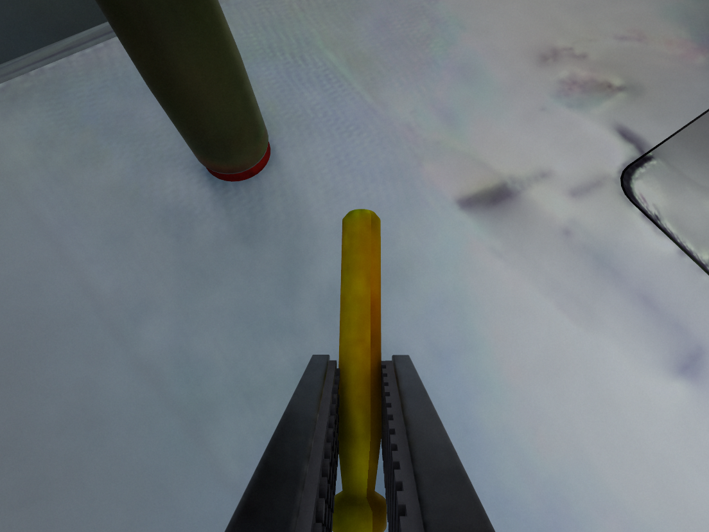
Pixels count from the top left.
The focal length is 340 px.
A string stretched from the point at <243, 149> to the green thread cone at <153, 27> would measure 6 centimetres.
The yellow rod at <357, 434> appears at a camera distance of 8 centimetres.
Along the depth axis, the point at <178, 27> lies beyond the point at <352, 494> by 3 centimetres.
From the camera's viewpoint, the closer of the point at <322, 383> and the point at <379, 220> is the point at <322, 383>.
